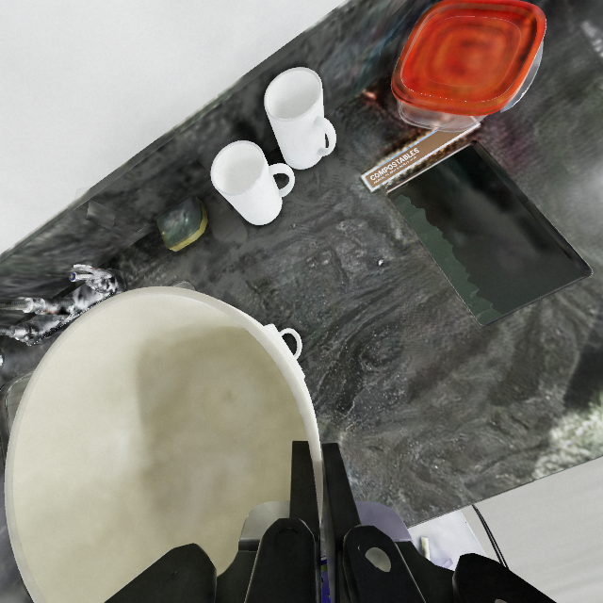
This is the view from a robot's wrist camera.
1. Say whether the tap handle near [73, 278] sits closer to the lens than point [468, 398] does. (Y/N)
N
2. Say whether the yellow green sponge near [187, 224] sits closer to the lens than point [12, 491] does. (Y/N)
N
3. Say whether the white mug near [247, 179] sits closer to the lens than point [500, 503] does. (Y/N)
Y
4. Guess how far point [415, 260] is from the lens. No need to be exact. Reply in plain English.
Point [415, 260] has a depth from the camera of 0.29 m.
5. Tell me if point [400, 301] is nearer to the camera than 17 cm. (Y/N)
N
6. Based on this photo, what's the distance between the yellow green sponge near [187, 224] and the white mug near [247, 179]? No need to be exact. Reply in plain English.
The vector from the yellow green sponge near [187, 224] to the white mug near [247, 179] has a length of 0.14 m.
